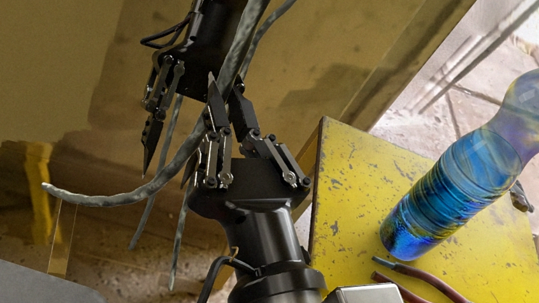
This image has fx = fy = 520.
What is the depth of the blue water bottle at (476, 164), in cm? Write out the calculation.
Real size ≈ 7.7 cm
Endpoints: (454, 142), (506, 193)
Apparent size = √((506 − 454)² + (193 − 142)²) = 73 px
Depth = focal length × real size / apparent size = 520 × 7.7 / 73 = 54.8 cm
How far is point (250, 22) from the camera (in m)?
0.364
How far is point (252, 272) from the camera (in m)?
0.335
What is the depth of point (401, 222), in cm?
63.1
